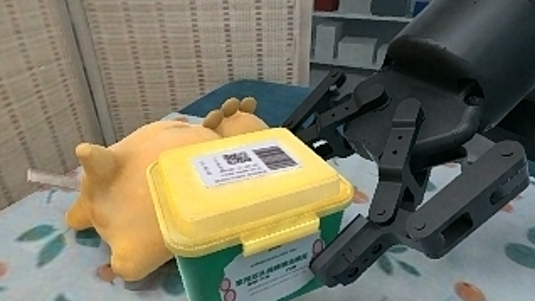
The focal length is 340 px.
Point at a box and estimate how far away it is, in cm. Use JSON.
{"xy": [234, 254], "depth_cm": 14.3}
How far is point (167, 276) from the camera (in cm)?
28.6
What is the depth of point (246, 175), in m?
0.15
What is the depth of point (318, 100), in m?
0.24
